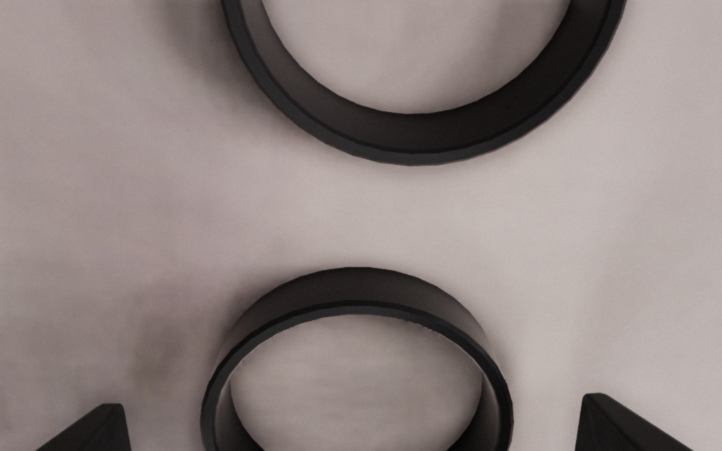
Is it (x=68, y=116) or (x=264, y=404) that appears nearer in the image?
(x=68, y=116)

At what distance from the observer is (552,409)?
0.416 ft

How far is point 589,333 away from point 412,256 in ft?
0.097

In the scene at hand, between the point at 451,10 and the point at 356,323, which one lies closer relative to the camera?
the point at 451,10

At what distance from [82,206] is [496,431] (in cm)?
6.5

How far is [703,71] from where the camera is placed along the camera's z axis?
102 mm

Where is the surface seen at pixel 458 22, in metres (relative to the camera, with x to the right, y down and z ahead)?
(0.012, -0.024, 0.099)

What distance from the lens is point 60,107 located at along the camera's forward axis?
10.3cm

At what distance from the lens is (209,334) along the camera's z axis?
119mm

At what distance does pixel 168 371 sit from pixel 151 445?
0.015m

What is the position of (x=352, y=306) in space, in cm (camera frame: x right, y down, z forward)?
(-0.1, 1.0, 10.5)

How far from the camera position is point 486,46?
0.329ft

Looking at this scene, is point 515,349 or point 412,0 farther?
point 515,349

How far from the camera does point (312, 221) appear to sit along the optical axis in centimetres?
11.1

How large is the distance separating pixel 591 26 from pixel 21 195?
0.075 meters

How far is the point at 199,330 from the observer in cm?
11.9

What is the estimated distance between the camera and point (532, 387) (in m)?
0.125
